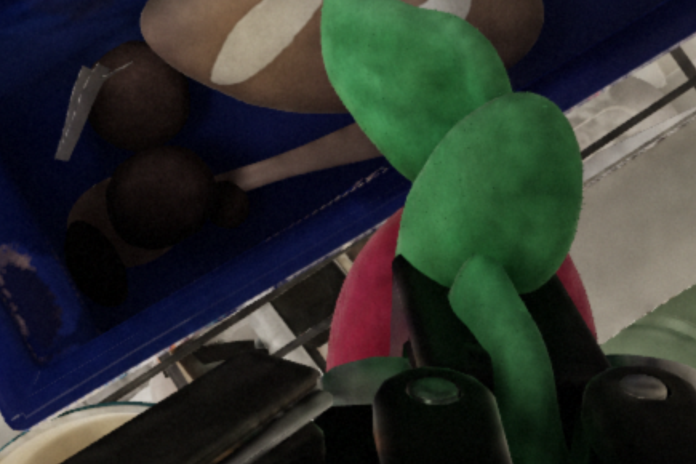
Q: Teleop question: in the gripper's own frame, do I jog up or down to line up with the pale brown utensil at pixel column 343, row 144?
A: For pointing at the pale brown utensil at pixel column 343, row 144, the required vertical shift in the end effector's frame is down.
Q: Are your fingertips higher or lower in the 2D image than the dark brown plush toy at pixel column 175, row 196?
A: The fingertips are lower in the 2D image.
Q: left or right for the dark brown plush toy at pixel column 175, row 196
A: Left, judging by the image.
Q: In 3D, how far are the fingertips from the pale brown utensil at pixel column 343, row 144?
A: roughly 28.1cm
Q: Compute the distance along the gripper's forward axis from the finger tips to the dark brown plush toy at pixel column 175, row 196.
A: Roughly 23.2cm ahead of the tips.
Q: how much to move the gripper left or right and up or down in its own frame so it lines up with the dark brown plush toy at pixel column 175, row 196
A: The gripper should go 5.8cm to the left and 6.7cm down.
